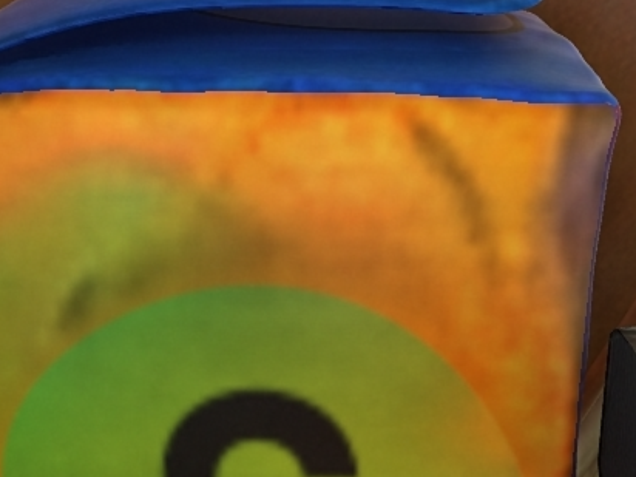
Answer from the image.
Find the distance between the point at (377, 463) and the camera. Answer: 12.8 centimetres
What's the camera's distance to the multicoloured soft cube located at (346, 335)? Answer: 12.4 centimetres
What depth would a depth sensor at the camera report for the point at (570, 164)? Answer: 12.1 centimetres
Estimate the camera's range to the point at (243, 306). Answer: 12.3 centimetres
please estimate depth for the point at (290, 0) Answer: 12.6 centimetres
